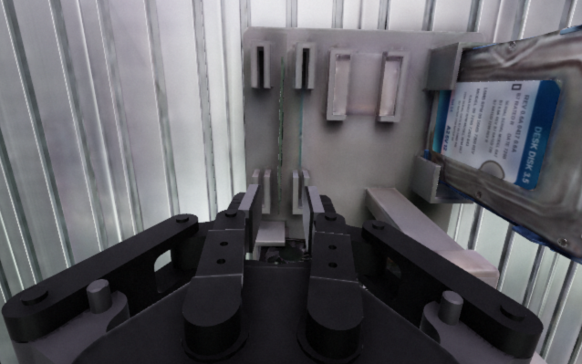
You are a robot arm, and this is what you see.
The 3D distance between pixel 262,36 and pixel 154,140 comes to 141mm.
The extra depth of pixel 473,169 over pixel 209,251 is 113mm.
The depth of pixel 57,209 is 293mm.
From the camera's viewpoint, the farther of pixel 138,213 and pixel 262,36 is pixel 138,213.
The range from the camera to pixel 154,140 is 263mm.
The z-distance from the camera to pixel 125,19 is 229mm.
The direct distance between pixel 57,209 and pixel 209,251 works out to 309mm.
